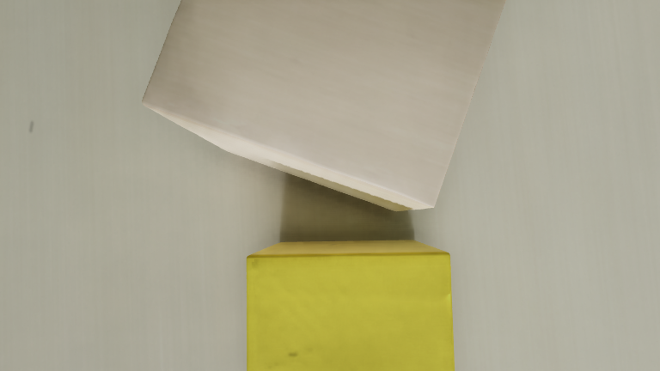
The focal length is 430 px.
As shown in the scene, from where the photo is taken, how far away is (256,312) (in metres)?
0.12

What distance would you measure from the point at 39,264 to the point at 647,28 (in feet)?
0.95

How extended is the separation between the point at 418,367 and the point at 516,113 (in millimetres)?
121

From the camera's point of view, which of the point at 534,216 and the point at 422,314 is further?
the point at 534,216

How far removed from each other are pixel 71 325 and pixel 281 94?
15.3 centimetres

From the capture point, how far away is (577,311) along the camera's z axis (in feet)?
0.59

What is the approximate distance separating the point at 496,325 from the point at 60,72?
0.22m

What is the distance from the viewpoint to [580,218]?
0.18m

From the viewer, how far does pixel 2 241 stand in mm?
191

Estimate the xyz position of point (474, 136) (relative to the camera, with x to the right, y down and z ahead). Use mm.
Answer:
(64, -22, 186)

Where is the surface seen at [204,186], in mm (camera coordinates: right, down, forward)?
(-56, 1, 189)

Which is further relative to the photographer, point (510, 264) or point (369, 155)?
point (510, 264)

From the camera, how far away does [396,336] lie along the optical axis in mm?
120

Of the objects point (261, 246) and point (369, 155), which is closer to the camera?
point (369, 155)

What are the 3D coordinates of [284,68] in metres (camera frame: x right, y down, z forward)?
(-0.012, -0.030, 0.109)

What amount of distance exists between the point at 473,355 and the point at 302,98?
0.447ft

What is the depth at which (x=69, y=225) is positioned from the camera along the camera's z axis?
19.0cm

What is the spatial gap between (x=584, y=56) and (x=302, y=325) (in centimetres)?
16.8

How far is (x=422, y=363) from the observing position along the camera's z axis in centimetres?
11.9

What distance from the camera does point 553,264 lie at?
0.18 metres

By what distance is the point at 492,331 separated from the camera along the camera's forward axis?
0.592 feet
